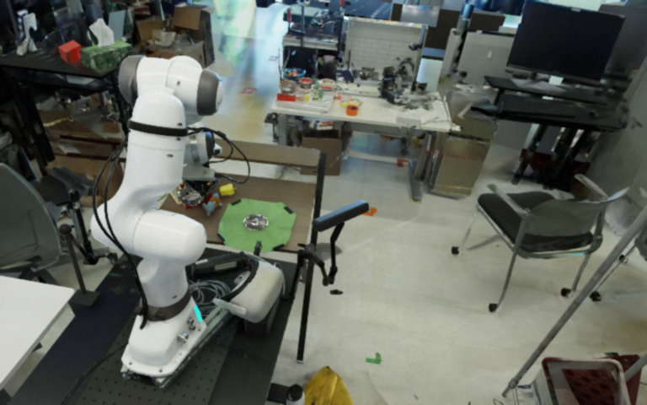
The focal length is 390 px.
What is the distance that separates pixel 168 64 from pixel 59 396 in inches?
33.09

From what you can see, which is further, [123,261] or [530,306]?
[530,306]

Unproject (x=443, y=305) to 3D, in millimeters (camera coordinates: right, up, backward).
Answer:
(682, -587, -2214)

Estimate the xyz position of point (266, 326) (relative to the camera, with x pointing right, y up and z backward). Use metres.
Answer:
(-0.160, -0.349, -1.096)

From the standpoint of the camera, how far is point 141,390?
968 millimetres

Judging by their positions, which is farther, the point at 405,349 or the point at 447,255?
the point at 447,255

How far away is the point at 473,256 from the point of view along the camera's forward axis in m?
2.542

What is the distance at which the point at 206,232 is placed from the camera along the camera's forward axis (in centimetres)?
153.4

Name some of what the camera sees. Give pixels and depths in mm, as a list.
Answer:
- silver pot lid [256,220]: 1578 mm
- green cloth [279,221]: 1610 mm

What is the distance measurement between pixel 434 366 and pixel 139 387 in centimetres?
142.5

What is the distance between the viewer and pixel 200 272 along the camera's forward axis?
4.037 ft

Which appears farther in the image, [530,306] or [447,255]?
[447,255]

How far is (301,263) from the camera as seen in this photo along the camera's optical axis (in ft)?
3.645

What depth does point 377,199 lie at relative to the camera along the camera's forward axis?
115.64 inches

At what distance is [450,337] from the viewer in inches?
80.90

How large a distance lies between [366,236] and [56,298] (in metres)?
1.785

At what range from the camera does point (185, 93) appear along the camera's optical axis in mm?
828

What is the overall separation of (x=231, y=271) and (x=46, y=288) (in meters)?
0.590
